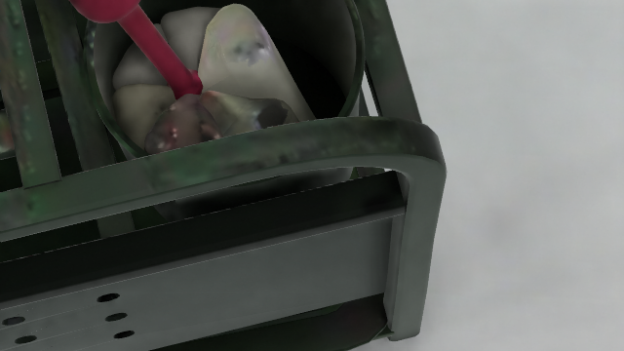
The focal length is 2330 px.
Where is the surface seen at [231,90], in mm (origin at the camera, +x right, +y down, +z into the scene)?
(-22, -23, 632)

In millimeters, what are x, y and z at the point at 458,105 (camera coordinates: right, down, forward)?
(51, -24, 811)

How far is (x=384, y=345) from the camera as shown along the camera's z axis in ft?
2.59

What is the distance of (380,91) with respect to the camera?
2.011 ft

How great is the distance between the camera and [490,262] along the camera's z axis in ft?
2.61

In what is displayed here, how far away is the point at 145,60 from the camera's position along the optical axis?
25.02 inches

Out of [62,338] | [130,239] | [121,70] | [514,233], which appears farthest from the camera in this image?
[514,233]

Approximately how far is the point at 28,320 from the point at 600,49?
25.5 cm

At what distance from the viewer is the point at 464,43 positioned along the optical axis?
0.82 meters

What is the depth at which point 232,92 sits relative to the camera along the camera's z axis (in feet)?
2.08

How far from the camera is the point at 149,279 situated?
0.65 meters

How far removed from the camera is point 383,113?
0.61 m

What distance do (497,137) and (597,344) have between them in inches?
3.13

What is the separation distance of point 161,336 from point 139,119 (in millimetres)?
120

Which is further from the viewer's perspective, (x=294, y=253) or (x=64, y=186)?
(x=294, y=253)

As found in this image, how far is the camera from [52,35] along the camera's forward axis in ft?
2.02

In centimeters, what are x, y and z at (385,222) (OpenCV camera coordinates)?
(2.1, 1.3, 65.5)

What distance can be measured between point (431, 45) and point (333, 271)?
14.3 cm

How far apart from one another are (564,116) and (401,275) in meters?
0.14

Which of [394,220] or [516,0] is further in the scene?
[516,0]

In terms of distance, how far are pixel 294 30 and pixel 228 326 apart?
0.349 ft

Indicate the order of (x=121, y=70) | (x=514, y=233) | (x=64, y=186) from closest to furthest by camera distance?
(x=64, y=186) < (x=121, y=70) < (x=514, y=233)

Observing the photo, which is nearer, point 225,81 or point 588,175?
point 225,81
